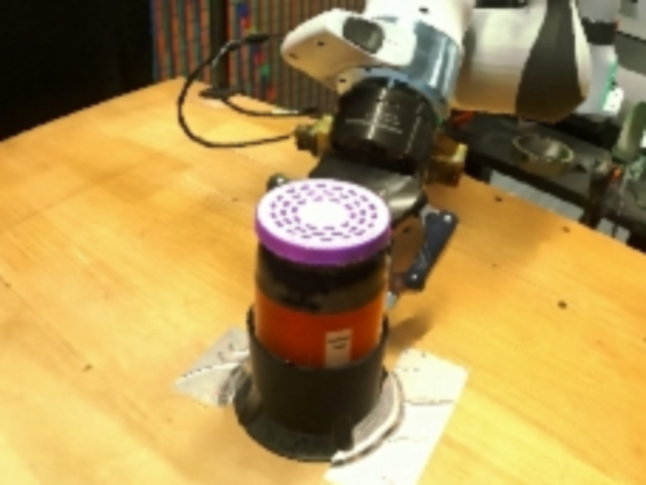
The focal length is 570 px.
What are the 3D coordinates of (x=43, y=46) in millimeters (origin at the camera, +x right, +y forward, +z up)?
(-435, 782, 313)

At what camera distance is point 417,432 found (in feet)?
1.077

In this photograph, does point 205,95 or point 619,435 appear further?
point 205,95

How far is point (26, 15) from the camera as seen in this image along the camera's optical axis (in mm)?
727

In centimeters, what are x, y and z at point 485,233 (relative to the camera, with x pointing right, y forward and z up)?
(15.5, 52.3, 0.9)

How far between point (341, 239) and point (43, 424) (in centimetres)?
22.6

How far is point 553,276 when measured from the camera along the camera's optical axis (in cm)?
47.2

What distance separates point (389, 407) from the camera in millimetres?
337

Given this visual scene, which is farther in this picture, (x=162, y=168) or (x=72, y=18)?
(x=72, y=18)

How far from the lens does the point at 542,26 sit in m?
0.412

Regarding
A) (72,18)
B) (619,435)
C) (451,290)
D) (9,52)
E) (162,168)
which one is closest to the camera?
(619,435)

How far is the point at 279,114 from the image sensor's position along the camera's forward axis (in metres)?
0.422

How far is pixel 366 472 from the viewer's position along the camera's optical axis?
303 millimetres

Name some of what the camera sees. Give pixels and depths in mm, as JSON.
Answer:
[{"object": "black round holder", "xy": [369, 446], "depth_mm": 314}]

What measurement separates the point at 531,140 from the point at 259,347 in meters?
0.582

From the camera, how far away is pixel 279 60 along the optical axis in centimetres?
141.3

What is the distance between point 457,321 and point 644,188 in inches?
17.97

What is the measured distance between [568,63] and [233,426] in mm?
367
